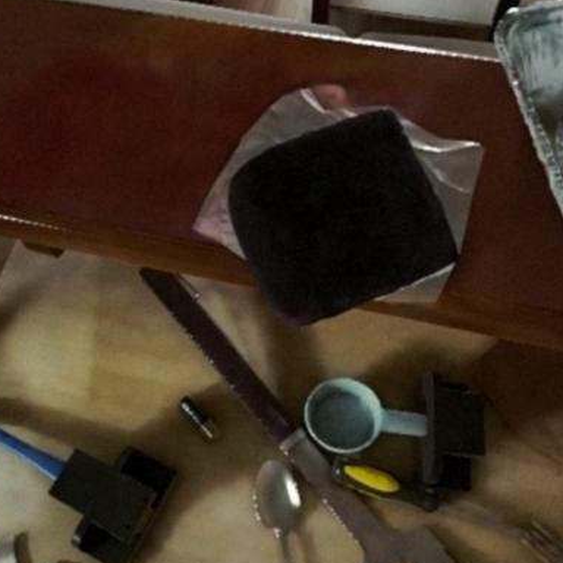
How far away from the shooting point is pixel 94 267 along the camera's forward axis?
74.3 centimetres

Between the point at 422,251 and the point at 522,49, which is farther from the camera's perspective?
the point at 522,49

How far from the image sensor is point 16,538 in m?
0.603

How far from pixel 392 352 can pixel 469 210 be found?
0.176 meters

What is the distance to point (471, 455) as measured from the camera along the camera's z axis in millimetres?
602

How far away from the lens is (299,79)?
659mm

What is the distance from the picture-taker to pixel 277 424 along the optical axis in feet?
2.099

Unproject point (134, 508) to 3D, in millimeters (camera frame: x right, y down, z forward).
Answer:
(-127, 195, 573)

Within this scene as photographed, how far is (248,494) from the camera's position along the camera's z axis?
625 millimetres

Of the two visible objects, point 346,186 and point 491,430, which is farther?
point 491,430

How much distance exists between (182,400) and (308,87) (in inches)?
12.66

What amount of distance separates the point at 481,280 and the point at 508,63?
0.583 feet

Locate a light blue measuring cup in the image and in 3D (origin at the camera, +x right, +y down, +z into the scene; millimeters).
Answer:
(345, 406), at (61, 121, 656)

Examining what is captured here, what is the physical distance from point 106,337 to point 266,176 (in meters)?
0.256

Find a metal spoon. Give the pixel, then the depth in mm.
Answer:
(271, 481), 623 mm

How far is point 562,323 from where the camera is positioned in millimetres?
541

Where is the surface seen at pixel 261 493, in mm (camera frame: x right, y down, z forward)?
(-18, 194, 618)

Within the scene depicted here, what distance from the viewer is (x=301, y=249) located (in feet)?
1.823

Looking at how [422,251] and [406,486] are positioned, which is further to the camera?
[406,486]
